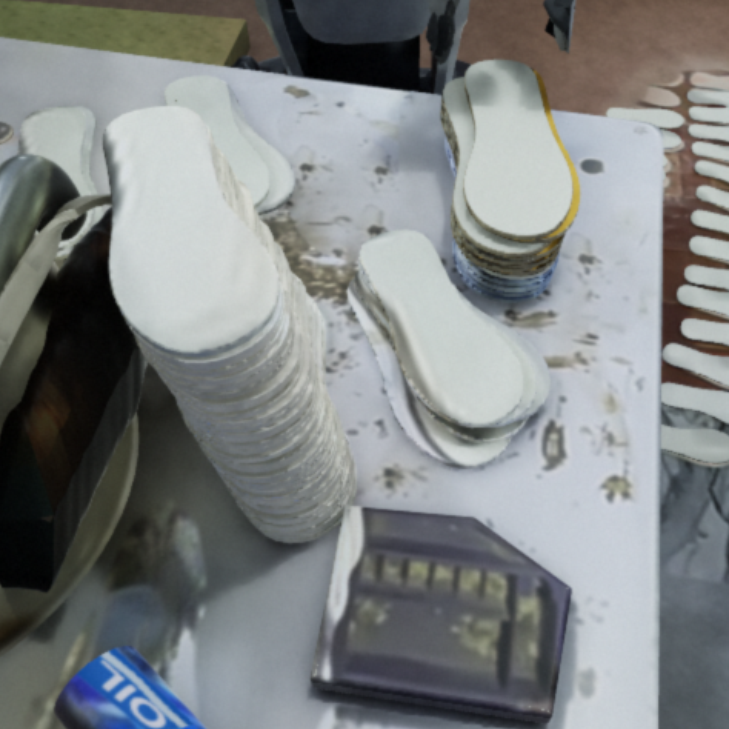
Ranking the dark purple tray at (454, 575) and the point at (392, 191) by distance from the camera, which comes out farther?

the point at (392, 191)

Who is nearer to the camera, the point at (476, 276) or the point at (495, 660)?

the point at (495, 660)

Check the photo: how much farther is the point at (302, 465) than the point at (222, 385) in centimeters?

about 6.2 cm

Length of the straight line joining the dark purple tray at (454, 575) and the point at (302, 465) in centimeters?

about 10.6 cm

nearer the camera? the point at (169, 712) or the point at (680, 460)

the point at (169, 712)

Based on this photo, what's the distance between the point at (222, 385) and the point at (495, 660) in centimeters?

about 20.1 cm

